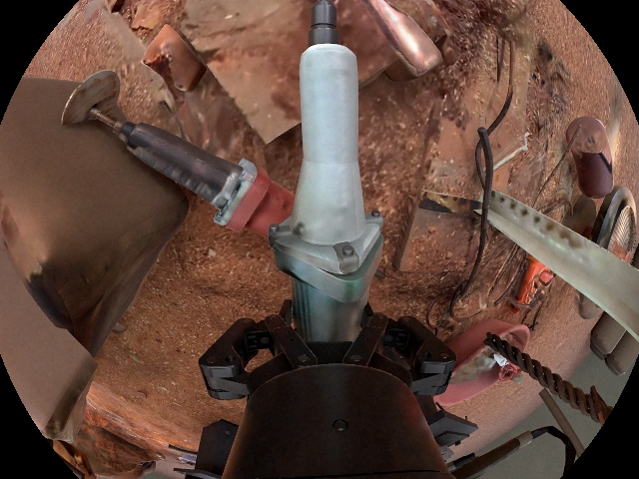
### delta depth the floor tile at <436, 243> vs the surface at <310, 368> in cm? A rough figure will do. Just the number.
25

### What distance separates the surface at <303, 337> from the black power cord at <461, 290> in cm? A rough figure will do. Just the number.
31

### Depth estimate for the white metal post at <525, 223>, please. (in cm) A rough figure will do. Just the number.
21

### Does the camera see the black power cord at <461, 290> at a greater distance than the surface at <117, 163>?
Yes

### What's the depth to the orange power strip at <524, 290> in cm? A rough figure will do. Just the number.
38

